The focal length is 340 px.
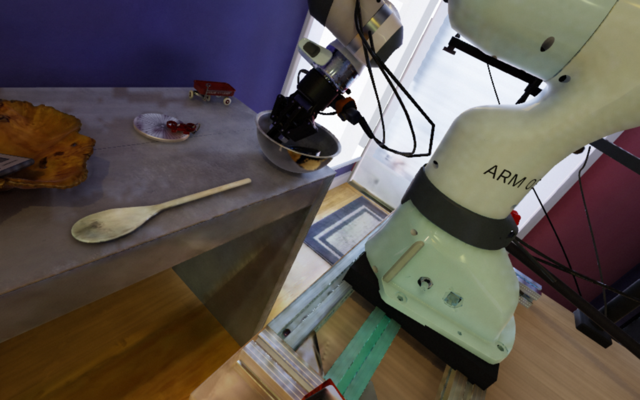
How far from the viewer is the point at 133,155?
595 millimetres

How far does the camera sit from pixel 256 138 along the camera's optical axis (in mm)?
817

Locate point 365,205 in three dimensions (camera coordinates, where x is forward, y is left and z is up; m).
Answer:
(2.288, -0.303, -0.035)

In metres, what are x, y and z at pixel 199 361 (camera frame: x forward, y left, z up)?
(1.108, 0.389, -0.523)

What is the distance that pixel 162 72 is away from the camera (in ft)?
2.817

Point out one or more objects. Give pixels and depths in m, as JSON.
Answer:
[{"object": "red toy wagon", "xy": [202, 90], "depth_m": 0.829}, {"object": "white round disc", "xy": [152, 124], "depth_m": 0.681}, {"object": "long handled utensil", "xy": [98, 226], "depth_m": 0.447}, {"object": "red key chain", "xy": [189, 129], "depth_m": 0.704}, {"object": "calculator", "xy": [6, 164], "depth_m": 0.409}]

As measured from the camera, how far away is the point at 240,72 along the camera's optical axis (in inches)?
41.75

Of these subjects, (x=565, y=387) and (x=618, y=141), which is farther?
(x=618, y=141)

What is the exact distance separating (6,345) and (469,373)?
1.200m

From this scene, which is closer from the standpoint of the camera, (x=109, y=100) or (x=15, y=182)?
(x=15, y=182)

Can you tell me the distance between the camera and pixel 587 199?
1.712 m

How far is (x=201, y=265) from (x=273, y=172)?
651mm

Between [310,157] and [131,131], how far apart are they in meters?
0.343

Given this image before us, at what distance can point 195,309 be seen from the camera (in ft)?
4.088

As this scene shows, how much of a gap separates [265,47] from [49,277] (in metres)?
0.911

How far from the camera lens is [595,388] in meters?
0.526

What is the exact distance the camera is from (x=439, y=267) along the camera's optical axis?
39.8cm

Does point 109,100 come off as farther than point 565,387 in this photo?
Yes
